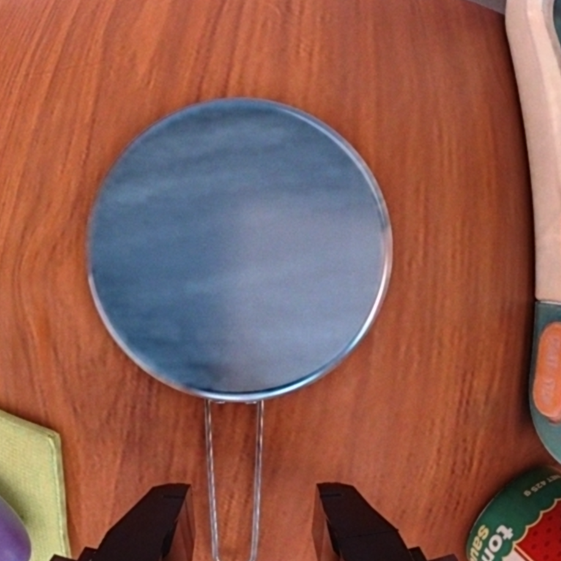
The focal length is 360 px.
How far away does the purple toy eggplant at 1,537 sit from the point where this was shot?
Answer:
7.8 centimeters
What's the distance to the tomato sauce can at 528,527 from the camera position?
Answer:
9.9 centimeters
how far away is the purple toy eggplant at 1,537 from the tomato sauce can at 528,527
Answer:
20.4 centimeters
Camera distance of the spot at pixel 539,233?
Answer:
12.3 centimeters
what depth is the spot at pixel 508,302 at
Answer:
12.9 centimeters
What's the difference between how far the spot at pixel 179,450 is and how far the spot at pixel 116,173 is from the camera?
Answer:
3.0 centimeters
